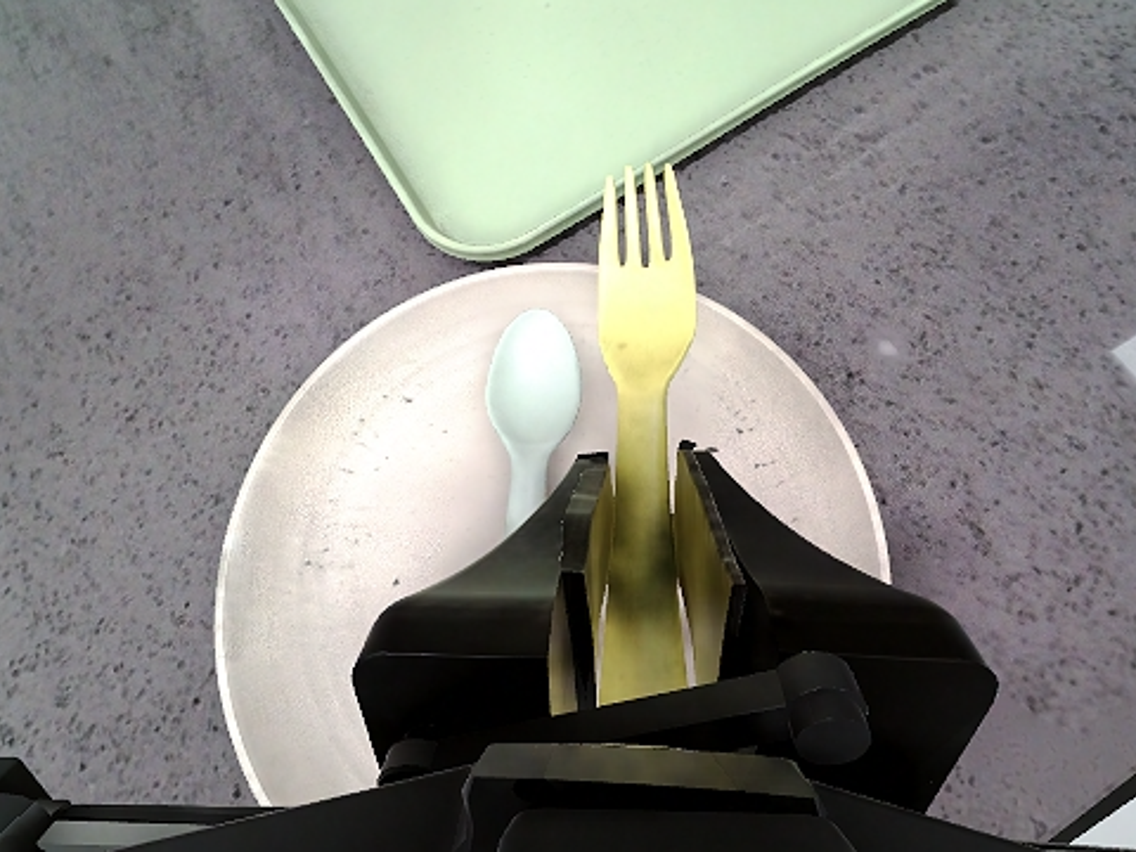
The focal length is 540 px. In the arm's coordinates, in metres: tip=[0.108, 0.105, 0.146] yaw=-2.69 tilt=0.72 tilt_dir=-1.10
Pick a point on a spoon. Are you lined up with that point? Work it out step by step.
Spoon: pixel (517, 377)
Going straight down, the gripper lands at: (640, 521)
Offset right in the picture: about -0.044 m
Offset up in the picture: about 0.050 m
Picture right, in the arm's axes = (cos(yaw), sin(yaw)) = (cos(-2.69), sin(-2.69)) = (-0.900, -0.436)
Picture up, in the arm's axes = (-sin(yaw), cos(yaw)) = (0.436, -0.900)
Move = offset right * picture right + offset up * picture up = -0.044 * (-0.900, -0.436) + 0.050 * (0.436, -0.900) = (0.061, -0.026) m
Goal = tip + move = (0.108, 0.105) + (0.061, -0.026) = (0.169, 0.079) m
Length of the move = sqrt(0.061^2 + (-0.026)^2) = 0.066 m
Lined up (within 0.02 m)? 0.066 >= 0.02, so no
